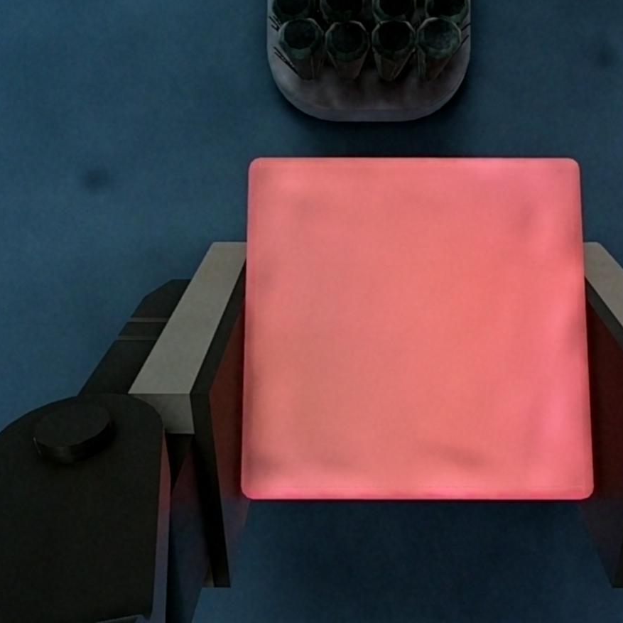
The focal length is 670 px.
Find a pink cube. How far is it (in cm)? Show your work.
Location: (461, 267)
Edges: (245, 327), (586, 328)
Span in pixels = √((586 − 245)² + (328 − 327)²) = 341 px
True span ≈ 3.5 cm
Distance from the camera = focal length × true span ÷ span in pixels = 670 × 3.5 ÷ 341 = 6.9 cm
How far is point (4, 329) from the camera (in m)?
0.13
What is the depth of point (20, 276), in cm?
12.8
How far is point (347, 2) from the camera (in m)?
0.11
